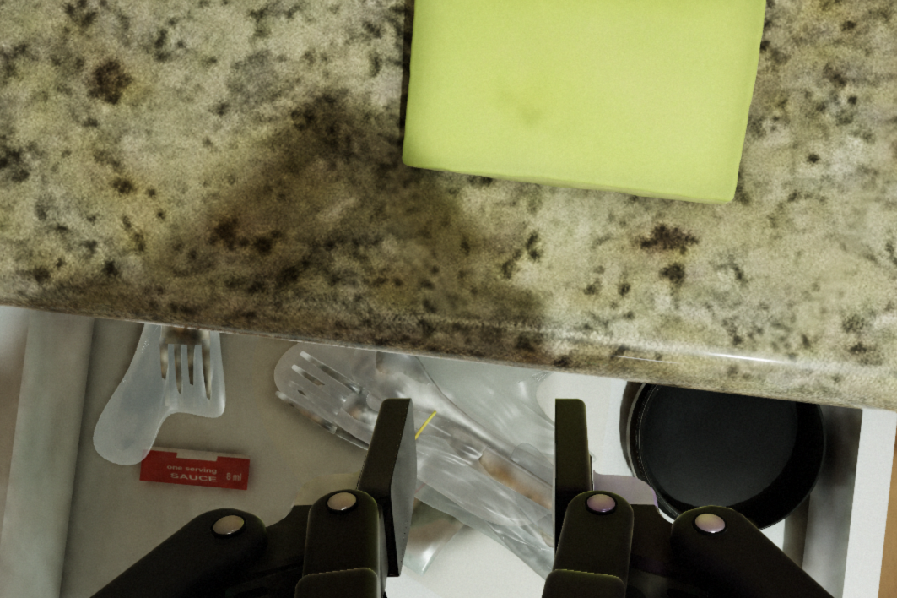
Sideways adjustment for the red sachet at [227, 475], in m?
Something like 0.143 meters left.
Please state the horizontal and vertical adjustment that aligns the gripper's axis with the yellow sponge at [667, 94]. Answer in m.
Shift 0.056 meters right and 0.060 meters up.
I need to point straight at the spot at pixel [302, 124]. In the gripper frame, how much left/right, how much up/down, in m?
It's 0.072 meters left and 0.046 meters up in the gripper's frame.
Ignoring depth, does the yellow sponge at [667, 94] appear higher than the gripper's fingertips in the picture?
Yes.
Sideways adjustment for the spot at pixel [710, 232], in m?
Something like 0.076 meters right.
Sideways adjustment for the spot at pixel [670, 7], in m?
Something like 0.056 meters right.
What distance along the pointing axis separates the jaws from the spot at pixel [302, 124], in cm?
Something like 13.9 centimeters.
